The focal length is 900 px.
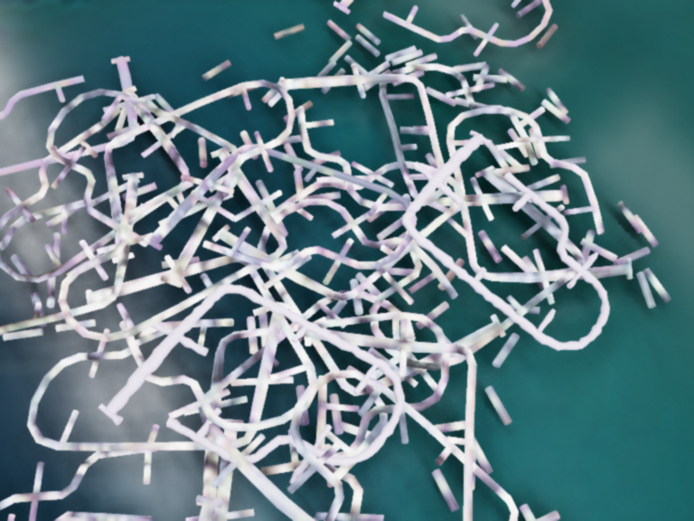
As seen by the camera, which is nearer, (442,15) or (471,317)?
(471,317)

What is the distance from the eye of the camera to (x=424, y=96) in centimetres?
23.9

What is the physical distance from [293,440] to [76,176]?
0.106 metres

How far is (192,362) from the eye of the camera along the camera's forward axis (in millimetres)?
211

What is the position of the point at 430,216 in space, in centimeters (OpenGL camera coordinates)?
(2.1, 1.1, -23.0)

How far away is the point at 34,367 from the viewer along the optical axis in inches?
8.37

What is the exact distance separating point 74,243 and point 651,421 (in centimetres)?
14.6

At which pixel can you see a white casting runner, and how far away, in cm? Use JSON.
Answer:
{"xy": [442, 175], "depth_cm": 21.1}

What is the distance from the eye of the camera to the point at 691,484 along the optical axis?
0.191m

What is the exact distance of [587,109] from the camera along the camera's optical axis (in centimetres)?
24.6

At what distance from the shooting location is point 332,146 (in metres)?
0.243

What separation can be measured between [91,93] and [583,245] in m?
0.129

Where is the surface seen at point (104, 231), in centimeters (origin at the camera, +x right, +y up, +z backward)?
(-6.2, 0.8, -23.2)

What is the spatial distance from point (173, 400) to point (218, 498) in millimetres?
34

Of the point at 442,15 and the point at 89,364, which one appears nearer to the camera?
the point at 89,364

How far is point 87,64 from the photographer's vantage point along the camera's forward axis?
0.263 m

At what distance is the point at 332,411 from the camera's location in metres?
0.198

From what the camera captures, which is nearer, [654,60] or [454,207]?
[454,207]
